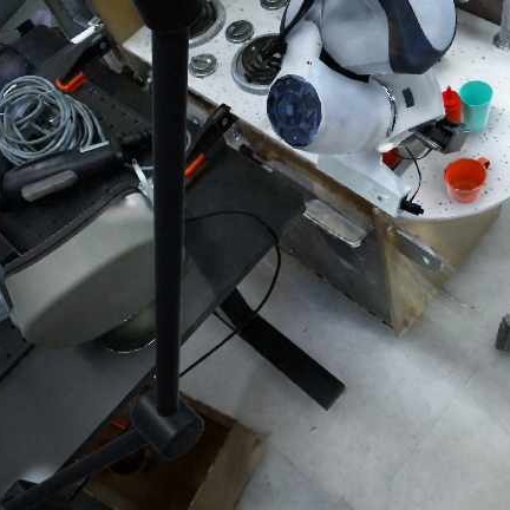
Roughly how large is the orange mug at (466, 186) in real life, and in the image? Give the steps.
Actual size ≈ 6.5 cm
Edge pixels: (466, 158), (466, 204)
Apparent size = 204 - 158 = 46 px
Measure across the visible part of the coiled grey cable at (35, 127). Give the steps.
Actual size ≈ 12.3 cm
Edge pixels: (7, 157), (68, 95)
Apparent size = √((68 - 7)² + (157 - 95)²) = 87 px
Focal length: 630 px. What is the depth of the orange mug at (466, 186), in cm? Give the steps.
Distance from the camera = focal length · actual size / apparent size = 630 · 6.5 / 46 = 89.0 cm
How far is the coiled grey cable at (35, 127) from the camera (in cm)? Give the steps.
Distance from the camera = focal length · actual size / apparent size = 630 · 12.3 / 87 = 89.1 cm
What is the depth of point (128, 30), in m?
1.180
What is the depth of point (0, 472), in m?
0.695
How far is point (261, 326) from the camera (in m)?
1.426
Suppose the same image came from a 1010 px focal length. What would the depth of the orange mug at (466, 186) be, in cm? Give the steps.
Distance from the camera = focal length · actual size / apparent size = 1010 · 6.5 / 46 = 142.7 cm
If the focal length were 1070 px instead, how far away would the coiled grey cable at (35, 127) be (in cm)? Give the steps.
Distance from the camera = focal length · actual size / apparent size = 1070 · 12.3 / 87 = 151.3 cm
